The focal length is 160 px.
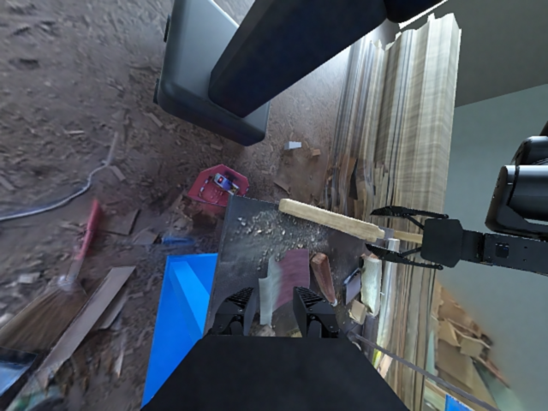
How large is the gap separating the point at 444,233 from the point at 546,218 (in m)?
0.099

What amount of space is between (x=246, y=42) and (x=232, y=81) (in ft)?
0.435

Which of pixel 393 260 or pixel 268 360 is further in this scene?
pixel 393 260

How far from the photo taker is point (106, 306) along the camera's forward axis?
66.1 cm

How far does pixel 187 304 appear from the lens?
1.630 feet

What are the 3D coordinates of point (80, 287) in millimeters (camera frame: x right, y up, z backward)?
(-756, -320, -628)

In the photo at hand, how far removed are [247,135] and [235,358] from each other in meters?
0.859

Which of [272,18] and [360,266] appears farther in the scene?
[360,266]

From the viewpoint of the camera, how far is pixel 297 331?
0.977 feet

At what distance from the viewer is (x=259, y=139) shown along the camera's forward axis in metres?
0.847

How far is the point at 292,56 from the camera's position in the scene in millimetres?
413

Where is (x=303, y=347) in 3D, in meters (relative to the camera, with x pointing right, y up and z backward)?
(0.013, -0.064, -0.072)

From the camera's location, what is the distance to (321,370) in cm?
6.1

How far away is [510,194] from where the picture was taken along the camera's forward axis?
22.6 cm

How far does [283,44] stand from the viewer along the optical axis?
0.387 metres

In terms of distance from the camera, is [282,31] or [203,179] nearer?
[282,31]

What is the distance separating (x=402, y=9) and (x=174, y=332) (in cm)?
133.9
